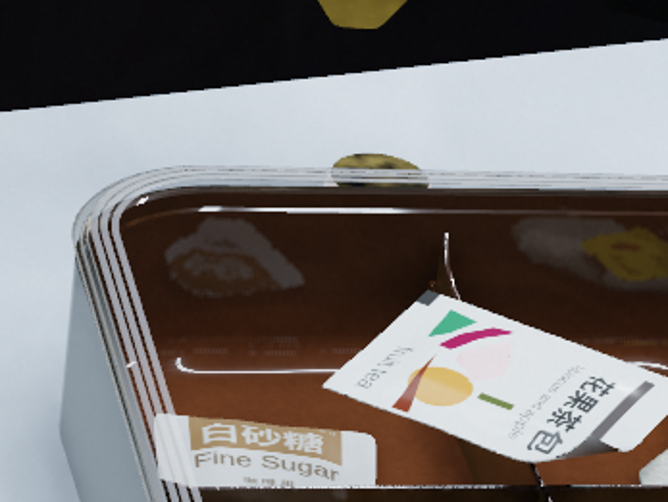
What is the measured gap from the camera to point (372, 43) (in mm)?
2817

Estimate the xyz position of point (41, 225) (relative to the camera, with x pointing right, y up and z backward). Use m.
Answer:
(-0.096, 0.008, -1.670)

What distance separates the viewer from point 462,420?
4.742ft

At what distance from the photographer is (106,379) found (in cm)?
147.5

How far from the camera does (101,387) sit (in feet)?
4.869

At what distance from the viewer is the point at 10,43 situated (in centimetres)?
270.8

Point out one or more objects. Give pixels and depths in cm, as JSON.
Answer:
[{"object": "white printed packet", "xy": [543, 404], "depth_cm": 145.4}]

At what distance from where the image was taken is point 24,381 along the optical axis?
1.583m

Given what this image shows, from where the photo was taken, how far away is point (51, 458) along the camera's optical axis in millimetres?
1545

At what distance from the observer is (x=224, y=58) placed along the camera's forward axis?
2.738 metres
